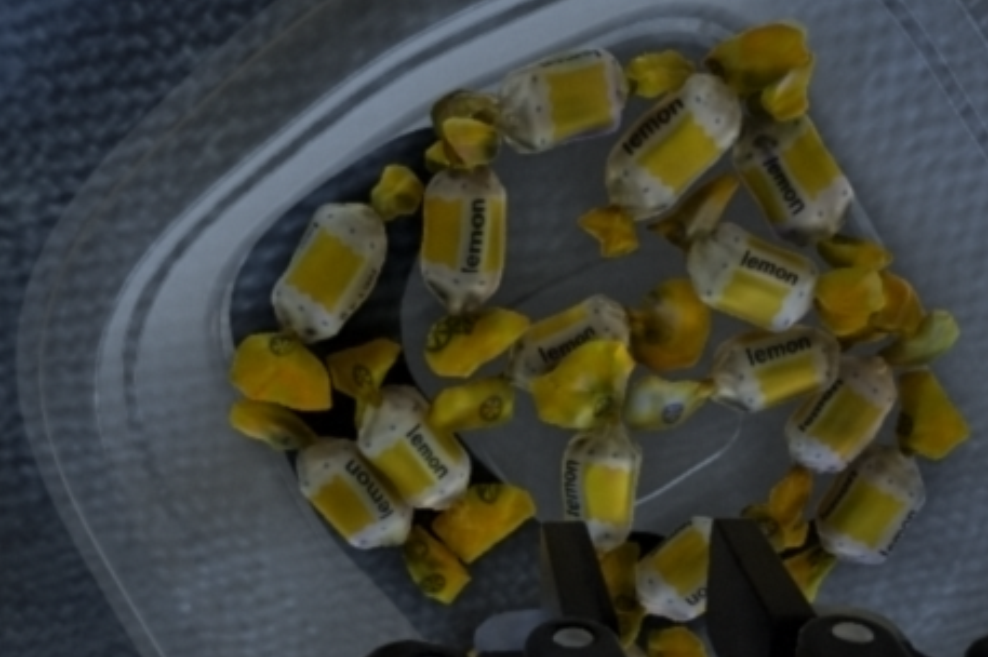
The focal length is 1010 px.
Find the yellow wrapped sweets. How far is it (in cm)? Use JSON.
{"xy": [591, 74], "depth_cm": 17.8}
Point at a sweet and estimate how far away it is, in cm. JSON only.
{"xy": [612, 491], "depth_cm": 20.0}
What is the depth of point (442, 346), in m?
0.198
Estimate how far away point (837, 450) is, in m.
0.208
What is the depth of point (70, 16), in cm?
18.3
